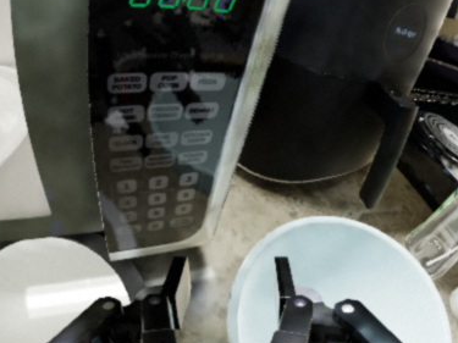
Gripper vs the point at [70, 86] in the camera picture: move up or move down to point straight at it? Up.
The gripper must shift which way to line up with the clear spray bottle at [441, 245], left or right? Right.
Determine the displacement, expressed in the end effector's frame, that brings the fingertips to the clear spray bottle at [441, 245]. Right 8.8 inches, down 2.4 inches, forward 4.4 inches.
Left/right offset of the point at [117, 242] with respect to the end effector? Left 3.2 inches.
